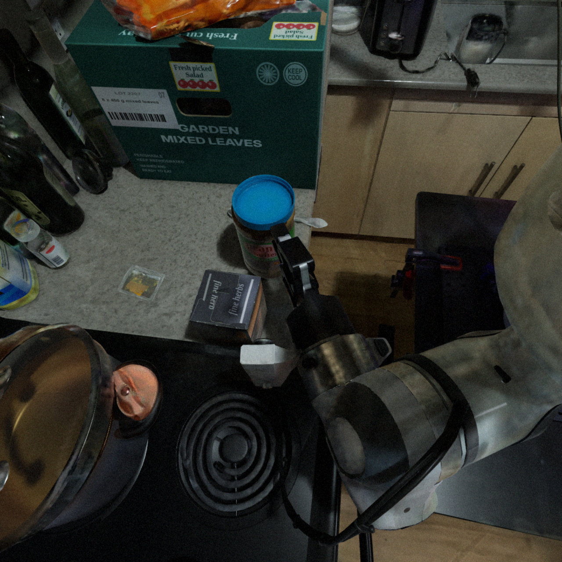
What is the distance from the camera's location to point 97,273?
2.284 ft

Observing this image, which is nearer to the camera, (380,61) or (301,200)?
(301,200)

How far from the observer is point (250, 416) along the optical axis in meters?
0.503

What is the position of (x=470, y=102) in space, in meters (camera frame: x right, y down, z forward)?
(0.535, -0.505, 0.987)

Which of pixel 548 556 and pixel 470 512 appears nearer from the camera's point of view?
pixel 470 512

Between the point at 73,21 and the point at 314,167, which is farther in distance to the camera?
the point at 73,21

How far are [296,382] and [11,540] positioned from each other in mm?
354

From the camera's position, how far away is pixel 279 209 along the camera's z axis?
0.523 meters

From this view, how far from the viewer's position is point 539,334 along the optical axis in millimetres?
108

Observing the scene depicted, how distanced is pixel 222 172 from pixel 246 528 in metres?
0.641

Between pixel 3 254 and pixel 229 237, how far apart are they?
1.303 ft

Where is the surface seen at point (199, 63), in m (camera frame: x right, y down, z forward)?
(-0.128, -0.342, 0.548)

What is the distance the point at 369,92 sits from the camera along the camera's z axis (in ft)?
3.286

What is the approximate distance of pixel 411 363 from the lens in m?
0.296

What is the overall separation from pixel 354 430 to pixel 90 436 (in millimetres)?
249

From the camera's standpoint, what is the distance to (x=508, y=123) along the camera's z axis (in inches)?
40.44

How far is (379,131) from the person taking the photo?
3.642 ft
